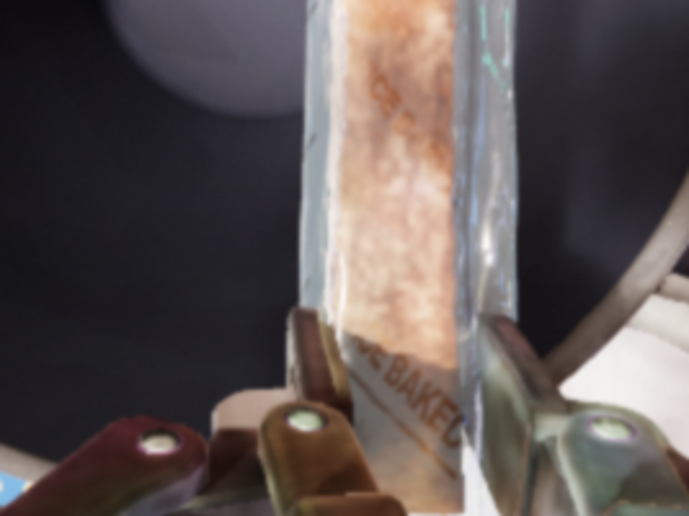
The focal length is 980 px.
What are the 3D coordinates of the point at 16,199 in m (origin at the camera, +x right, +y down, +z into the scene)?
(-0.123, -0.022, 0.355)

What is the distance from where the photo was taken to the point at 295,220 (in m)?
0.400

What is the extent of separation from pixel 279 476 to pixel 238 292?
24.7 cm

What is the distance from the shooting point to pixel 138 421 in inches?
4.70

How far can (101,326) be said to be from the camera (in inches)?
12.91

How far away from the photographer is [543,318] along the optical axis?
0.269 meters

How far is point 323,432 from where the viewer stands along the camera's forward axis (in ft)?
0.401

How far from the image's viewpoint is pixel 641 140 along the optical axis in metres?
0.264

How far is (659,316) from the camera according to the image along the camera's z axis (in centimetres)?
52.5

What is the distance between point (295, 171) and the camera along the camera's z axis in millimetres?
440

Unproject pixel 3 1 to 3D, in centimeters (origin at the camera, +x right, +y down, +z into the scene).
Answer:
(-14.4, -10.9, 39.5)

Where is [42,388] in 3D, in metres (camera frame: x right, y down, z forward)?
(-0.093, 0.040, 0.294)

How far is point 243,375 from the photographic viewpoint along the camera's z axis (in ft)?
1.031
